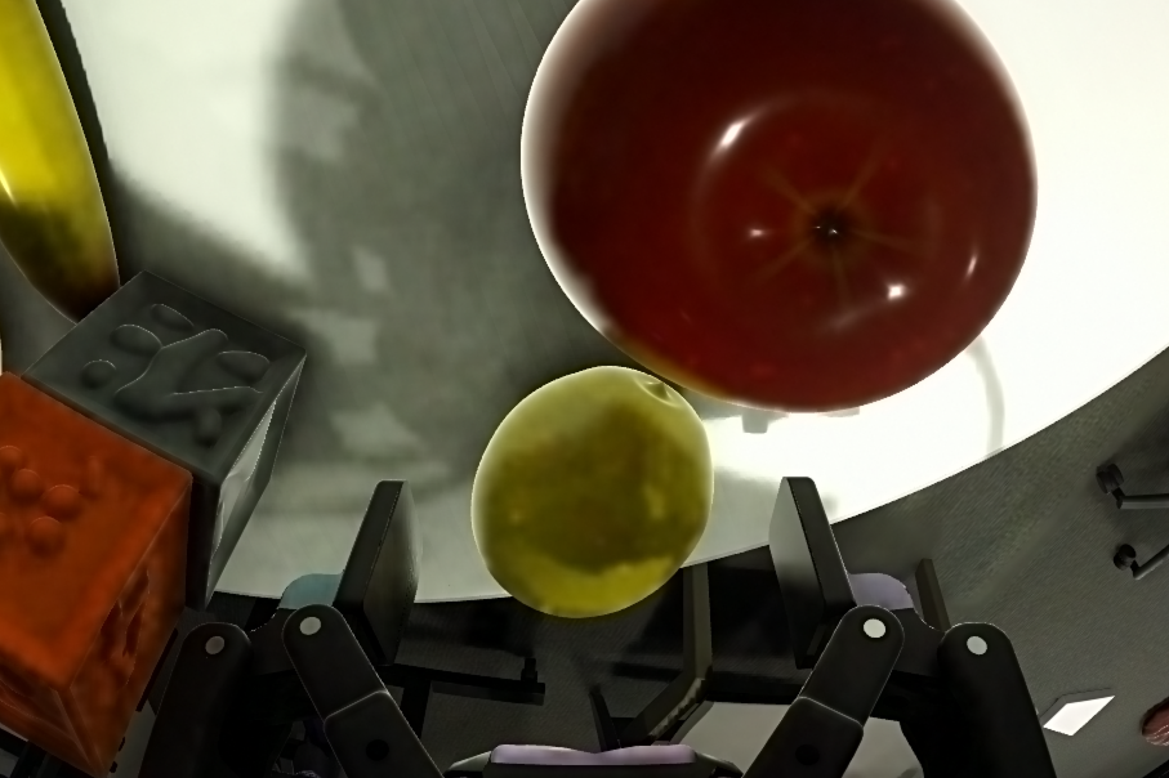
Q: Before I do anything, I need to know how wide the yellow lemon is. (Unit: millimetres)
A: 57 mm
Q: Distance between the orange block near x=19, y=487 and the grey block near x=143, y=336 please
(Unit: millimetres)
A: 53 mm
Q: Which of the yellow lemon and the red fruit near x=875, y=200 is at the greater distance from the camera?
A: the yellow lemon
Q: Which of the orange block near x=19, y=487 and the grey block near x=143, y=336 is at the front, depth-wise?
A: the orange block
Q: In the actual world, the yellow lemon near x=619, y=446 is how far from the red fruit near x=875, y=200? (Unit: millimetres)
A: 72 mm
